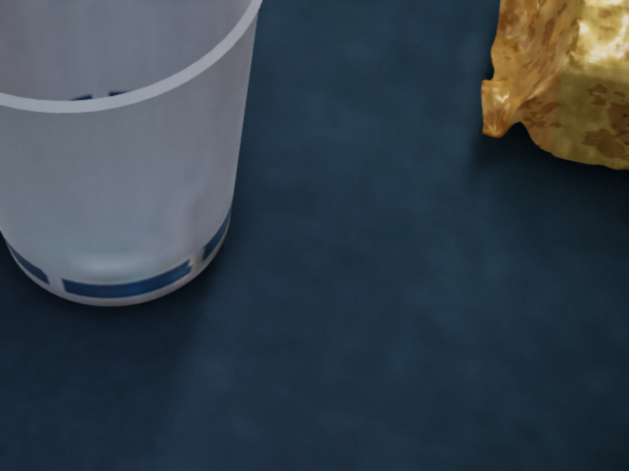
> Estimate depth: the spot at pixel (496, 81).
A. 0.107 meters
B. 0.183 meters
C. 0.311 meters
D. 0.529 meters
D
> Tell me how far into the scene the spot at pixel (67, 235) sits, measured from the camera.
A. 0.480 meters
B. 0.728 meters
A
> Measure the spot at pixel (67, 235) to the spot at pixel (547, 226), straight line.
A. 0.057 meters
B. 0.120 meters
B
